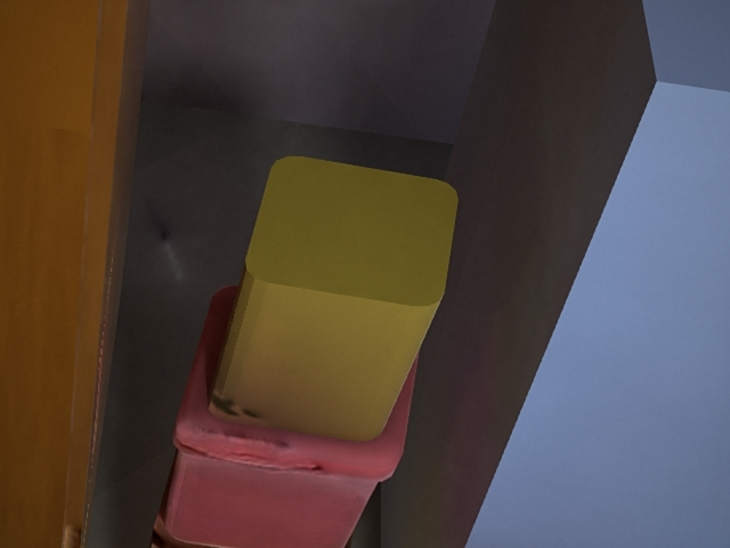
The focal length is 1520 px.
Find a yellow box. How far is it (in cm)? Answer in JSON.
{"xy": [374, 268], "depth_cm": 116.9}
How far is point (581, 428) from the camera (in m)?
1.240
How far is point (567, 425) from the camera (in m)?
1.237
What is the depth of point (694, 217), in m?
1.053
